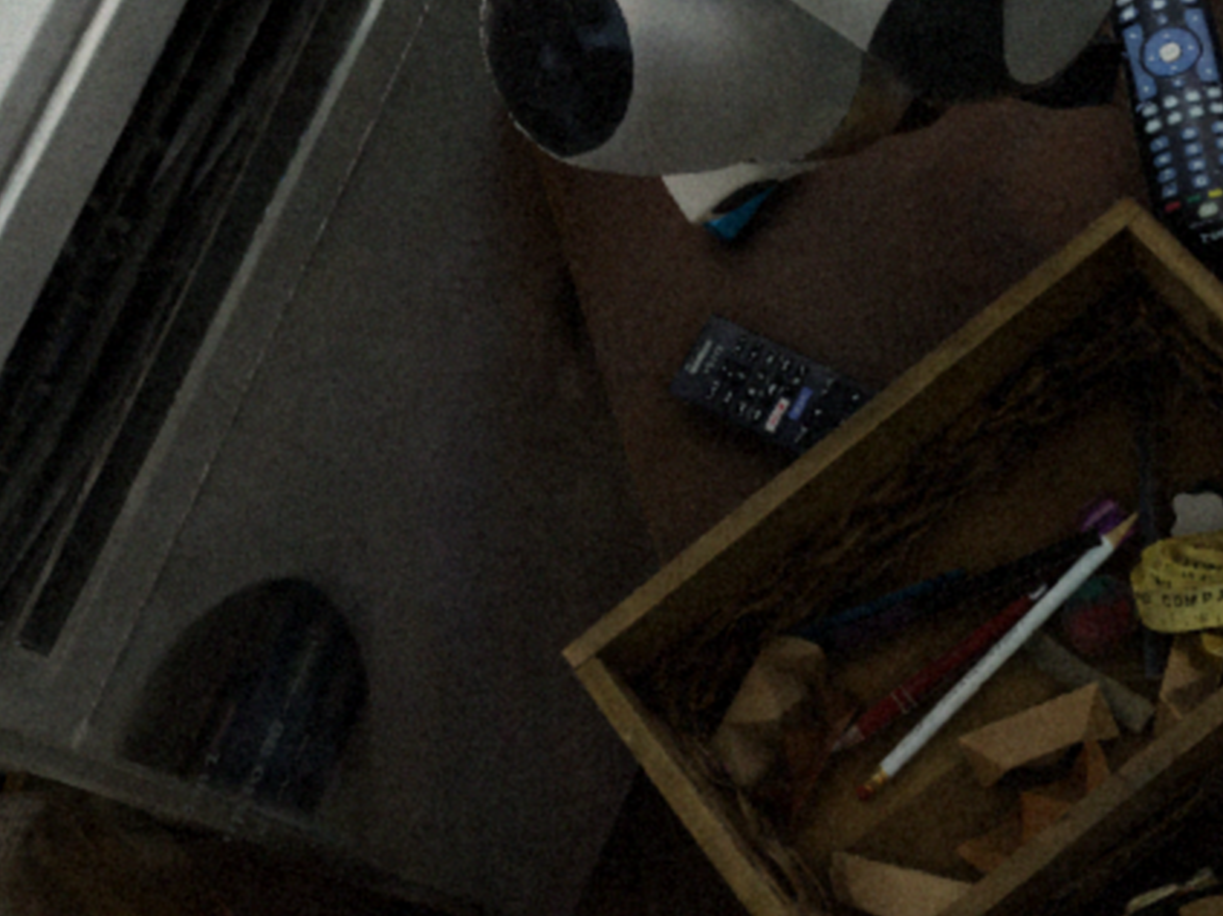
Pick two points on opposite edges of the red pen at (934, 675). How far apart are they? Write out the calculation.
Actual span ≈ 11.8 cm
Edge pixels: (833, 750), (1049, 592)
Span in the image = √((1049 − 833)² + (750 − 592)²) = 268 px
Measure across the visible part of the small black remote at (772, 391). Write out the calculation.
Actual span ≈ 4.6 cm
Edge pixels: (752, 435), (793, 349)
Span in the image = √((793 − 752)² + (435 − 349)²) = 95 px
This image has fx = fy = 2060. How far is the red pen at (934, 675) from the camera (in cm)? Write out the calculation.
Distance from the camera = focal length × actual span ÷ span in the image = 2060 × 11.8 ÷ 268 = 90.7 cm
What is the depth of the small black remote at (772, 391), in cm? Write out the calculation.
Distance from the camera = focal length × actual span ÷ span in the image = 2060 × 4.6 ÷ 95 = 99.7 cm
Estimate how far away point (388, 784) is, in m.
1.202
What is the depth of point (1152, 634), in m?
0.881
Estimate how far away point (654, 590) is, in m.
0.847
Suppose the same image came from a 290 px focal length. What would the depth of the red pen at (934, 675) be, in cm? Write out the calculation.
Distance from the camera = focal length × actual span ÷ span in the image = 290 × 11.8 ÷ 268 = 12.8 cm
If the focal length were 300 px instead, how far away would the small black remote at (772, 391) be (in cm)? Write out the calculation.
Distance from the camera = focal length × actual span ÷ span in the image = 300 × 4.6 ÷ 95 = 14.5 cm
